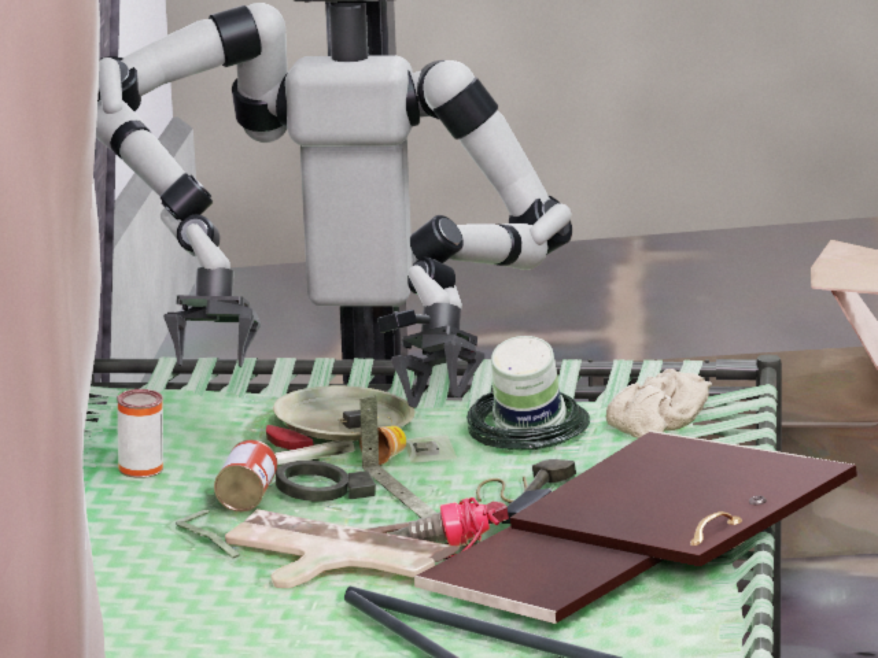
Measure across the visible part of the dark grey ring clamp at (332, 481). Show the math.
True span ~ 14.4 cm
Endpoints: (276, 481), (372, 481)
Span in pixels = 372 - 276 = 96 px
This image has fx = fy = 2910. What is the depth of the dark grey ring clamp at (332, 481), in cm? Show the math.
Distance from the camera = focal length * true span / span in pixels = 2910 * 14.4 / 96 = 436.5 cm
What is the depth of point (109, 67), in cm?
454.2
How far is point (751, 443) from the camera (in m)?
5.141
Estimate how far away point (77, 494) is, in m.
2.513
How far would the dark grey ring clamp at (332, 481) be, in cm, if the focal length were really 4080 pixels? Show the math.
Distance from the camera = focal length * true span / span in pixels = 4080 * 14.4 / 96 = 612.0 cm
